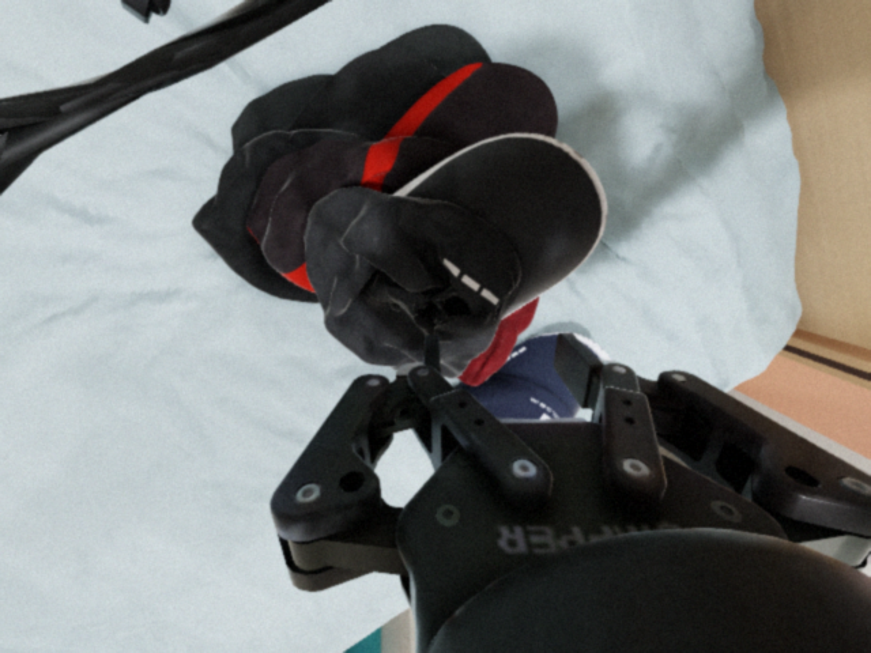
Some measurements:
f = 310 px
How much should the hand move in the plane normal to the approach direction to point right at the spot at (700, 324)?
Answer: Right: 337 mm; down: 84 mm.
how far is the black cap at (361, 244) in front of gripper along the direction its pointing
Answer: About 62 mm.
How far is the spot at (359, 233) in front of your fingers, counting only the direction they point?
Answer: About 62 mm.
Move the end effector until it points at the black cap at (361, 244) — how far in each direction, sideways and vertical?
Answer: Left: 83 mm; up: 47 mm.
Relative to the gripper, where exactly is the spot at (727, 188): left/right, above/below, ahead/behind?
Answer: Right: 299 mm; up: 89 mm; forward: 229 mm.
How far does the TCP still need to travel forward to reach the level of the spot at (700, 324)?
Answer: About 246 mm.
